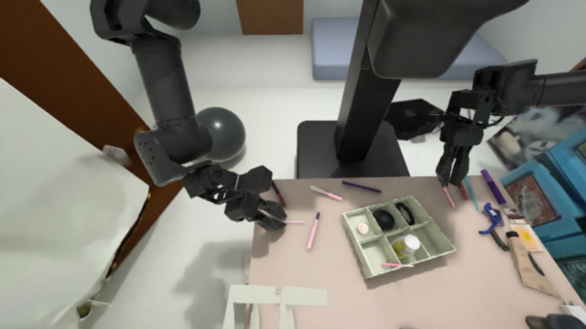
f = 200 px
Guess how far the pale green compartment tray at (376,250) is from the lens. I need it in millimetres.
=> 544mm
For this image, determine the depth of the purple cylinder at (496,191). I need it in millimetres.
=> 620mm
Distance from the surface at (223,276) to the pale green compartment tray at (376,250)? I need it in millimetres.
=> 857mm
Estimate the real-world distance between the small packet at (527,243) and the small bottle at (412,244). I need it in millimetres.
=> 370mm
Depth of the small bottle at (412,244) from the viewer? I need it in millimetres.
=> 467mm
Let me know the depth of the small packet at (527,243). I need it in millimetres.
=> 544mm
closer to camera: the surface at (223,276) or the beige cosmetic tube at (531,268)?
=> The beige cosmetic tube at (531,268)
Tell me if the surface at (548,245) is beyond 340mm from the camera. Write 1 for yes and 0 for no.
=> 1
